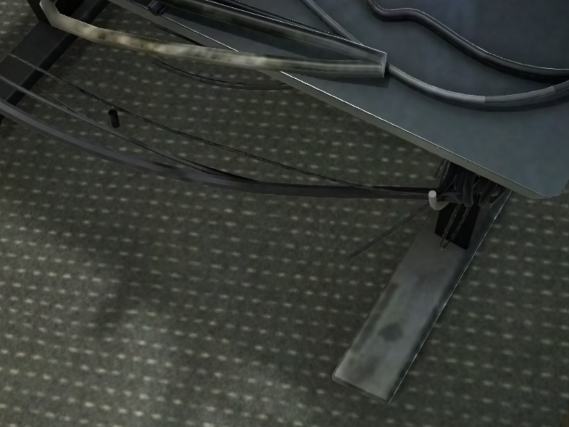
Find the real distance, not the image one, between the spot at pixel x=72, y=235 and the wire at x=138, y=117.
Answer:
64 centimetres
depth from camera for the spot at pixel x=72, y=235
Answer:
120 centimetres
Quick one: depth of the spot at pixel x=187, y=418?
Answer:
105 centimetres
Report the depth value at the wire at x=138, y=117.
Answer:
62 centimetres
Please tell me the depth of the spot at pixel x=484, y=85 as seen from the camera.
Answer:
39 centimetres
